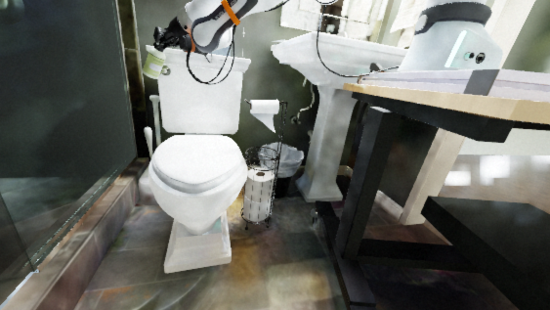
the white tissue roll located at [263, 108] z distance from camera (millimetres) = 780
measured depth of the toilet seat located at [200, 188] (millimetres) = 569
range to pixel [423, 107] (millimetres) = 418
measured depth of pixel [47, 300] (millimetres) = 487
far object the soap bottle located at [149, 68] vs pixel [398, 154] = pixel [398, 154]
pixel [305, 131] observed depth (millimetres) = 1456
the plunger handle located at [152, 99] or the toilet lid located at [198, 156] farther away = plunger handle
the toilet paper roll located at [247, 209] z distance from camera (millimetres) = 955
